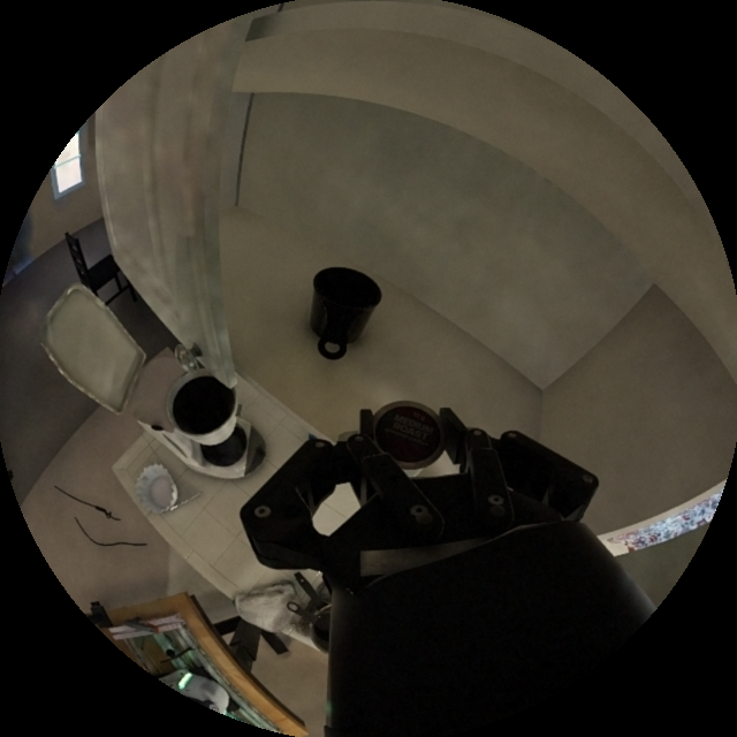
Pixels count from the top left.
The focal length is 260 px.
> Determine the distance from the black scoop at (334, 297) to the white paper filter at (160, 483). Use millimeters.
About 673 mm apart.
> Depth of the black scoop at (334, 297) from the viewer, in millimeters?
Roughly 324 mm.
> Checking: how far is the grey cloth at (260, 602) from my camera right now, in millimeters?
It's roughly 392 mm from the lens.
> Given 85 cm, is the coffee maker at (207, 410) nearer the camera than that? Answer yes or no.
Yes
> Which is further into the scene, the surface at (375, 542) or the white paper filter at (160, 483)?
That would be the white paper filter at (160, 483).
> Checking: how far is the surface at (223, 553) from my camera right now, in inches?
Around 18.0 in.
